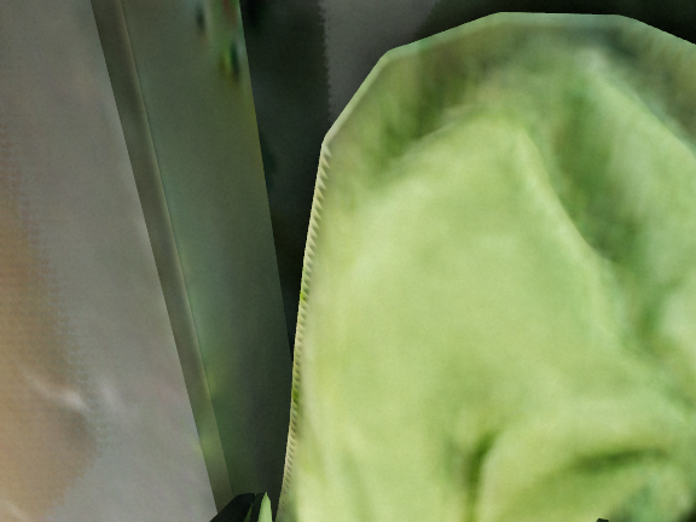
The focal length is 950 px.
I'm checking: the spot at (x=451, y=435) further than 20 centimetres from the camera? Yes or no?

No

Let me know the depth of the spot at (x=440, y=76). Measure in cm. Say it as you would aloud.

Seven centimetres

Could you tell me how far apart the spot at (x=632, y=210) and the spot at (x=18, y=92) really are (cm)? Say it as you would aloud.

Five centimetres

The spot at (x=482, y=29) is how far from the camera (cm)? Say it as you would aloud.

Seven centimetres

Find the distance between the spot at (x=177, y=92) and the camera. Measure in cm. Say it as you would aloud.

Eight centimetres

